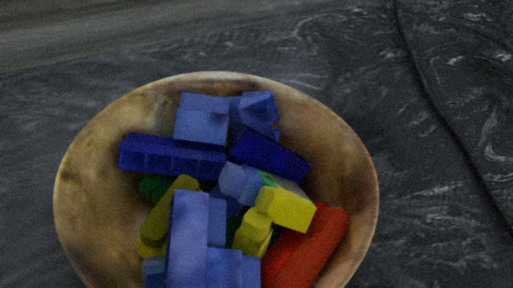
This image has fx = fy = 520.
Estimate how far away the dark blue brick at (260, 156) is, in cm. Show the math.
Physical span: about 9.8 cm
Edge pixels: (233, 141), (301, 179)
Span in pixels = sqrt((301 - 233)^2 + (179 - 141)^2) = 78 px
Depth = focal length * physical span / span in pixels = 520 * 9.8 / 78 = 65.3 cm
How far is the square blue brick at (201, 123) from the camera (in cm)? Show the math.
Physical span: about 5.8 cm
Edge pixels: (199, 142), (205, 95)
Span in pixels = sqrt((205 - 199)^2 + (142 - 95)^2) = 47 px
Depth = focal length * physical span / span in pixels = 520 * 5.8 / 47 = 64.2 cm
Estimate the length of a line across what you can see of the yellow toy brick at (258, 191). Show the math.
Physical span: about 12.2 cm
Edge pixels: (219, 176), (314, 214)
Span in pixels = sqrt((314 - 219)^2 + (214 - 176)^2) = 102 px
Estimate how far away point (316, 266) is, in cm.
55.9
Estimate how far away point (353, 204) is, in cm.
61.1
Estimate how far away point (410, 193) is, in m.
0.71
